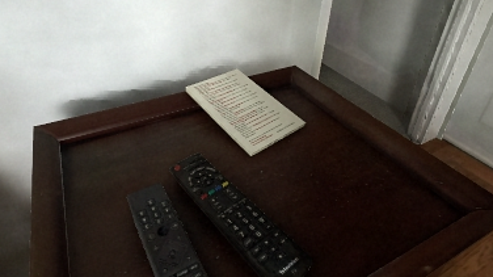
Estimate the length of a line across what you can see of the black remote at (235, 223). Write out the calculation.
Physical size ≈ 5.0 cm
Edges: (223, 236), (254, 204)
Size in pixels = √((254 − 223)² + (236 − 204)²) = 45 px
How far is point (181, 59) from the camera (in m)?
0.690
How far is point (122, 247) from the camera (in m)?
0.353
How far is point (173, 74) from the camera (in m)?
0.697
